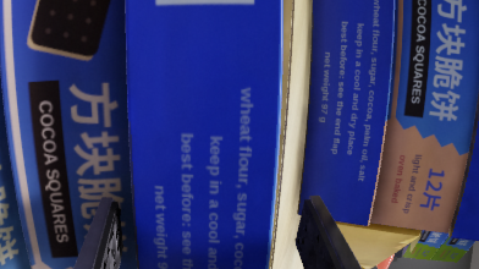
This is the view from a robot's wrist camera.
Do I correct left or right to get aligned with the spot at pixel (453,1)? Right, judging by the image.
Estimate the distance between the camera and the spot at pixel (453,1). Roughly is fine. Close to 6in.
How far vertically does the spot at pixel (453,1) sit from the gripper's forward line, in the gripper's own frame? Roughly is fine. Nudge it 3in up.
